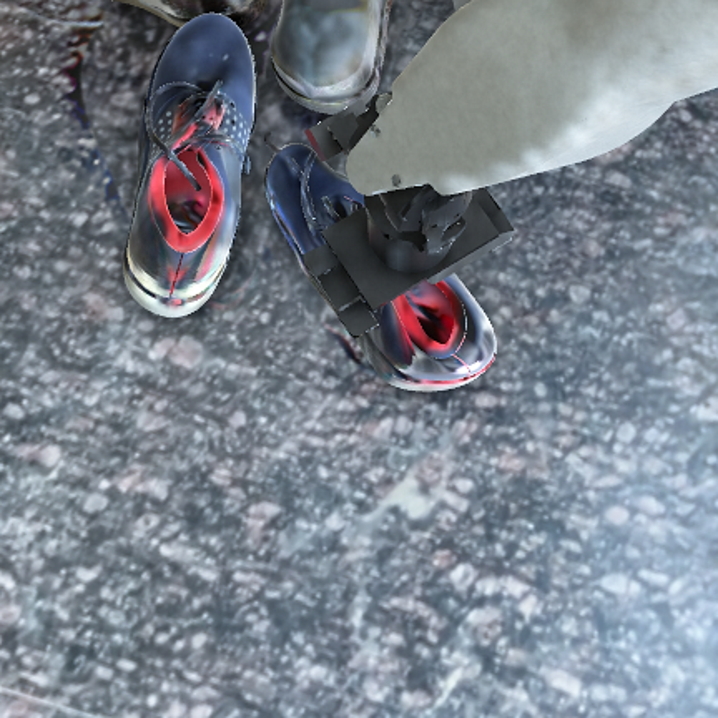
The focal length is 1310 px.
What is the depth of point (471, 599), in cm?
99.9
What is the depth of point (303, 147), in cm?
102.9
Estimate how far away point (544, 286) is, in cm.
106.8
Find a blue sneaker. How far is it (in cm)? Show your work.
Location: (183, 271)
Edges: (170, 317), (212, 13)
Size in the image = sqrt((212 - 170)^2 + (317 - 13)^2) = 307 px
Actual size: about 24.7 cm
Depth = focal length * actual size / size in the image = 1310 * 24.7 / 307 = 105.4 cm
